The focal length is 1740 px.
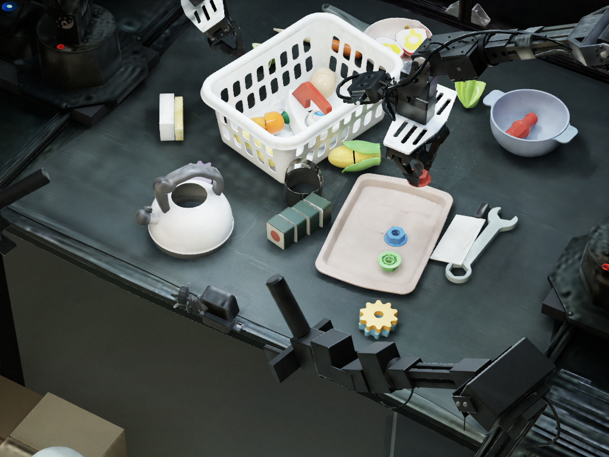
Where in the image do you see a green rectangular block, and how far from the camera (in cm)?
[291,215], 251.8 cm

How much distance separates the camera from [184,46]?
9.326 ft

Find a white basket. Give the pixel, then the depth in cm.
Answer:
[311,25], 271.8 cm

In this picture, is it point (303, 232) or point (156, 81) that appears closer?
point (303, 232)

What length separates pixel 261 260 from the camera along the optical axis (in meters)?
2.505

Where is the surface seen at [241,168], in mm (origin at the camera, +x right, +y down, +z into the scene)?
(-96, -91, 2641)

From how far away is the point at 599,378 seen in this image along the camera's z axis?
2.354 metres

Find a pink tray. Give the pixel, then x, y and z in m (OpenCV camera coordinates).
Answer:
[359,216], at (0.081, -0.017, 2.565)

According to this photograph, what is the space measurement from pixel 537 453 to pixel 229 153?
0.707 metres

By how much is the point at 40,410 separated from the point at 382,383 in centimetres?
109.0

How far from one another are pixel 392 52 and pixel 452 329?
0.481 metres

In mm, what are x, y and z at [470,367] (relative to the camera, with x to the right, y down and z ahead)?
(179, 150, 1877)

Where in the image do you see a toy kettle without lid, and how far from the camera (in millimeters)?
[184, 219], 2475 millimeters

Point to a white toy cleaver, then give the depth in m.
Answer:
(460, 239), 2.522 m

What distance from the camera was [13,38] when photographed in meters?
2.749

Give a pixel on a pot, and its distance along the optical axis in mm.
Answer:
(520, 105), 2704 mm

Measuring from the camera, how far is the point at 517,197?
102.25 inches

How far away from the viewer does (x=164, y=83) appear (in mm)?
2780

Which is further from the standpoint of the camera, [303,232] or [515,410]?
[303,232]

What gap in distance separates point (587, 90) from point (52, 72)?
84.8 cm

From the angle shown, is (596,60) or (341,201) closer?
(596,60)

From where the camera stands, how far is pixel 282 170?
258.3 centimetres

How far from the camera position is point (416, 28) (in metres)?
2.827
